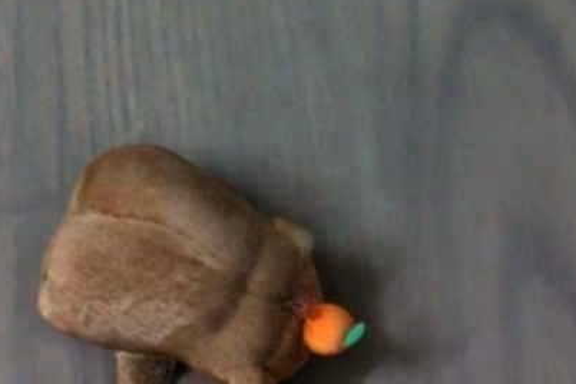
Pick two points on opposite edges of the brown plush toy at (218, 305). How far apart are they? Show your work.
True size ≈ 11.4 cm
Edges: (61, 220), (309, 355)
Apparent size = √((309 − 61)² + (355 − 220)²) = 282 px
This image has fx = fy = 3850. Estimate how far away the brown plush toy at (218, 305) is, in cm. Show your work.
Depth = focal length × true size ÷ apparent size = 3850 × 11.4 ÷ 282 = 155.6 cm
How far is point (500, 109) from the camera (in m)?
1.61
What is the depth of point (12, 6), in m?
1.61
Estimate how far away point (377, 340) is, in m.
1.58
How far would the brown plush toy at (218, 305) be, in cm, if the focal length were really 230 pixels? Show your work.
Depth = focal length × true size ÷ apparent size = 230 × 11.4 ÷ 282 = 9.3 cm
